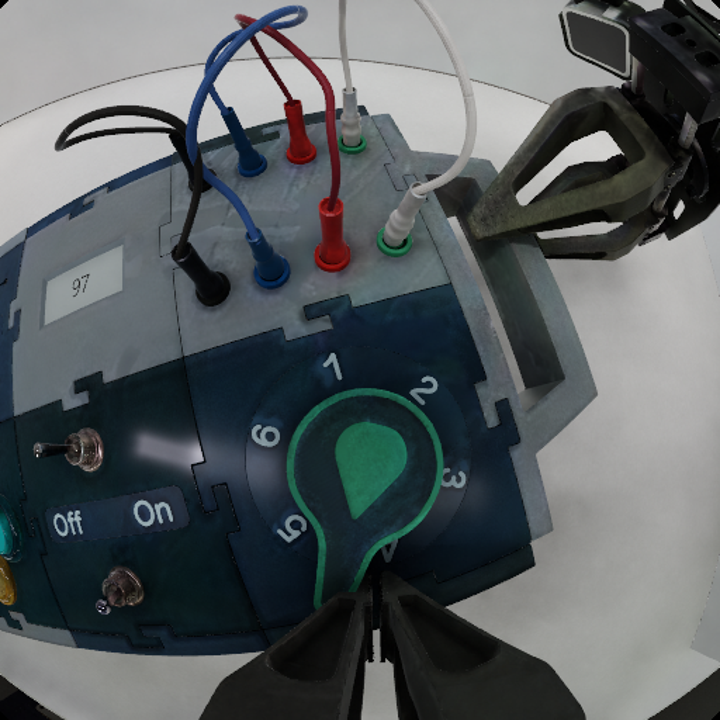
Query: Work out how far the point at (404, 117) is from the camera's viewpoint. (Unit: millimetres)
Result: Its depth is about 246mm.
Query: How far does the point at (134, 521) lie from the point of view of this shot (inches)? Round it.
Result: It's about 4in away.
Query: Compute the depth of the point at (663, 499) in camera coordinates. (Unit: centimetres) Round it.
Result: It's 18cm away.
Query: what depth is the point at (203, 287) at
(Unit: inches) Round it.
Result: 4in, roughly.
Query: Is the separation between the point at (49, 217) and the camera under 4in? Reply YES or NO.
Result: NO
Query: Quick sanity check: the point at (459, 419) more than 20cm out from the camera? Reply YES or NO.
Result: NO
